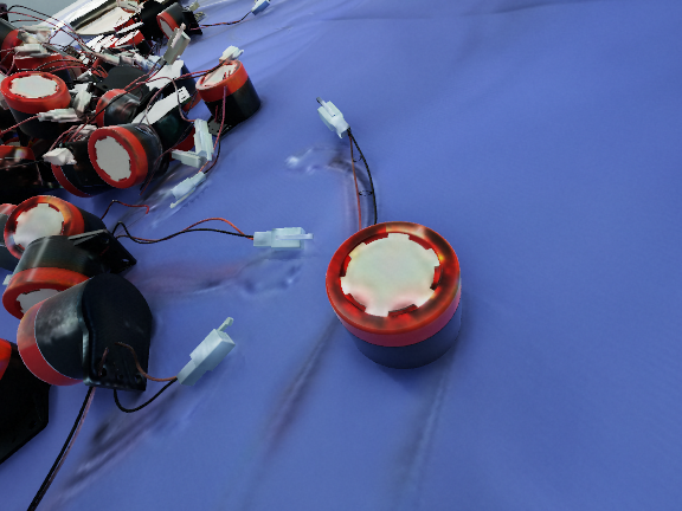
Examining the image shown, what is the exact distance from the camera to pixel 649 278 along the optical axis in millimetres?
145

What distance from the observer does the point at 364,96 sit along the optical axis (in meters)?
0.292

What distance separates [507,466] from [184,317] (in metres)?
0.176

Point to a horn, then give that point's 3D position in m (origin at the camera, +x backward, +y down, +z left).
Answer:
(415, 278), at (-0.129, 0.009, -0.027)

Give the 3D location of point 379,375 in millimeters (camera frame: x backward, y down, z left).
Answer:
(-148, 53, -16)

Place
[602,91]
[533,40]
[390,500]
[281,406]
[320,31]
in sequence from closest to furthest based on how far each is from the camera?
[390,500] < [281,406] < [602,91] < [533,40] < [320,31]

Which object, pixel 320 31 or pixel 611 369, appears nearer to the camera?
pixel 611 369

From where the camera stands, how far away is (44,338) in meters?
0.154

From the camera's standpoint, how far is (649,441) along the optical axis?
116 millimetres

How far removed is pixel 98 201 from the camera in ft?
1.082

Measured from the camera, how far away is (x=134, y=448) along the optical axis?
15.8 cm

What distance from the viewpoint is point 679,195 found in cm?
16.3

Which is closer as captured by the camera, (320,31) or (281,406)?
(281,406)

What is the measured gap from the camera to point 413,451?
0.129m

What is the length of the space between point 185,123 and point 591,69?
0.333 m

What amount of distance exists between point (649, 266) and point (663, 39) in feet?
0.585

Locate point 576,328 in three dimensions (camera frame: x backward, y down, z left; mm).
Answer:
(-140, 29, -92)

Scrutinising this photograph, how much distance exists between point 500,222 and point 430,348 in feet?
0.272
